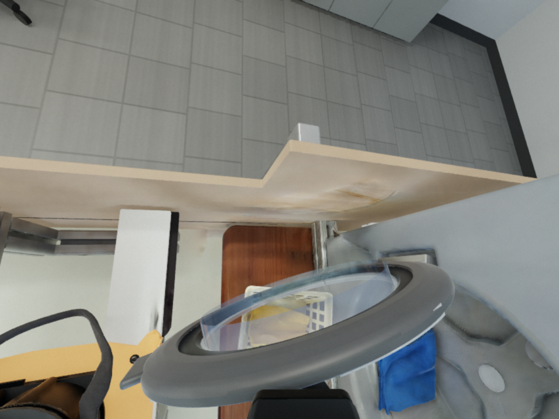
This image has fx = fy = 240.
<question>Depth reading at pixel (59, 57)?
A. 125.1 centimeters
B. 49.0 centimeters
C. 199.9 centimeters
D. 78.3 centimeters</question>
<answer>A</answer>
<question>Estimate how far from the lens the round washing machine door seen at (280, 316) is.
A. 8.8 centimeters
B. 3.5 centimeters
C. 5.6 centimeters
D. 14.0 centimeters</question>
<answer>D</answer>
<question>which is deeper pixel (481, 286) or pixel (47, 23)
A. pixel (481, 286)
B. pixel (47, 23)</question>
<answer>B</answer>
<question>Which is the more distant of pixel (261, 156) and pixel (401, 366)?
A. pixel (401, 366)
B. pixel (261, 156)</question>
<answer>B</answer>
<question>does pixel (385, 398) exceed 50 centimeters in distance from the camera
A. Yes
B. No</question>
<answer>B</answer>
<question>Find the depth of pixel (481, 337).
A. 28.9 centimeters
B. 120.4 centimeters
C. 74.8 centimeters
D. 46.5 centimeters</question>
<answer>A</answer>
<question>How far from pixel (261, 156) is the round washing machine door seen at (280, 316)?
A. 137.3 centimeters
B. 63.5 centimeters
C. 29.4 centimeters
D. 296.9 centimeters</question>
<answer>A</answer>
